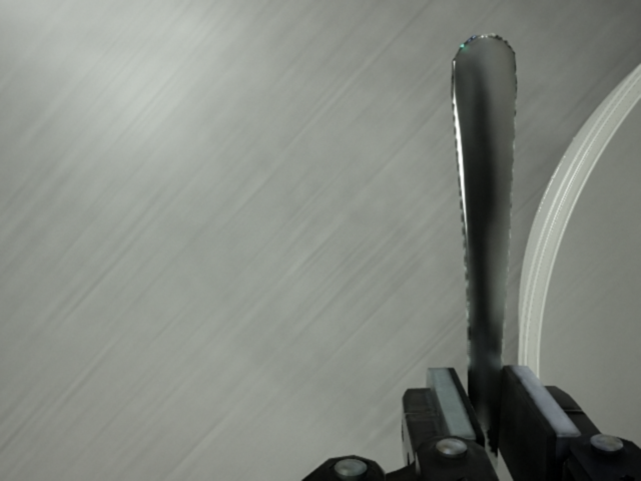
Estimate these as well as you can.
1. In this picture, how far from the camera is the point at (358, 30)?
Roughly 246 millimetres.
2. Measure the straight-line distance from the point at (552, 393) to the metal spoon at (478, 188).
Roughly 49 millimetres.
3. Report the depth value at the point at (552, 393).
Roughly 148 millimetres.
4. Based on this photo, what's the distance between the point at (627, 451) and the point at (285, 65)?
Roughly 180 millimetres.
